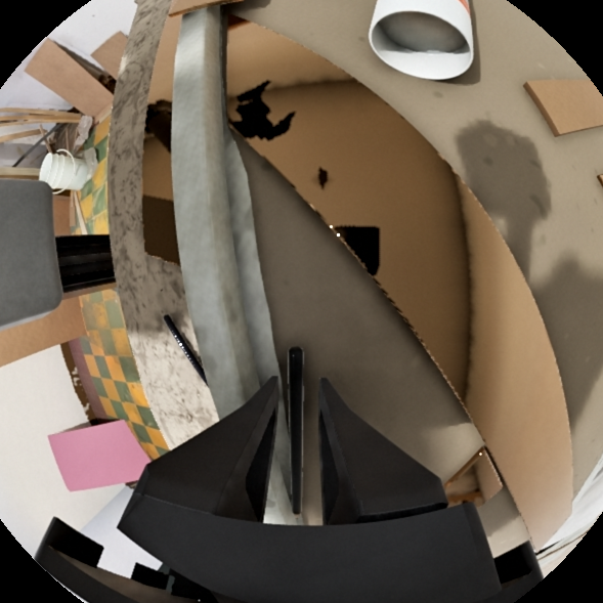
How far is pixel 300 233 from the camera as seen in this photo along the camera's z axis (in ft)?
0.373

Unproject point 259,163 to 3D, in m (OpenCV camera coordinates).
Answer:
(-0.020, -0.068, 0.111)

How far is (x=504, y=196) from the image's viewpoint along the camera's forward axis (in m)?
0.088

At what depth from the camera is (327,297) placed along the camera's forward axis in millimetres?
117

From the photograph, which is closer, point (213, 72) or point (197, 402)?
point (213, 72)

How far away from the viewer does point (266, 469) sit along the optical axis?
0.082 meters

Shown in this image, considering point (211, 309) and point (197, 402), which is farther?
point (197, 402)

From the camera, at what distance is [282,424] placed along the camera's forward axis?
0.437 feet

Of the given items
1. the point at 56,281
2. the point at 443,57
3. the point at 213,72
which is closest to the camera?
the point at 443,57

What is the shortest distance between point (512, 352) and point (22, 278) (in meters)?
0.404

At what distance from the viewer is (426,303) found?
0.335 ft

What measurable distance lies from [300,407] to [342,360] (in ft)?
0.110

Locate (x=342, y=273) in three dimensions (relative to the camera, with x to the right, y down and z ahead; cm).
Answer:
(1.9, -1.3, 11.3)

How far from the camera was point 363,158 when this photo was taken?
0.096m

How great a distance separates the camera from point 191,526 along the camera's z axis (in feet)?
0.095

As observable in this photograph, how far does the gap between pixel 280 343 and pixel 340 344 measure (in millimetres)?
30

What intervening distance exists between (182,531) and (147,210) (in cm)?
25.2
